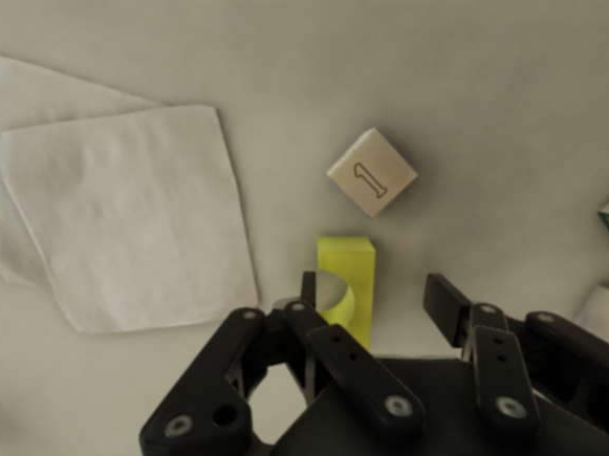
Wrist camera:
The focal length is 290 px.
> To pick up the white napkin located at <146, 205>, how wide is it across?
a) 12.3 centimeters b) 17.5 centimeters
a) 12.3 centimeters
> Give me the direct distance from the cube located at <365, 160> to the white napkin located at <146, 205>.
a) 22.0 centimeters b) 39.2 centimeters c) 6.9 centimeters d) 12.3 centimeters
d) 12.3 centimeters
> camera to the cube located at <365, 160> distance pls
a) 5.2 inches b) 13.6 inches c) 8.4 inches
a) 5.2 inches
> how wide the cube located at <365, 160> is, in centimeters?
3.0 centimeters
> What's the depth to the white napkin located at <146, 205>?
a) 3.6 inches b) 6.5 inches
b) 6.5 inches
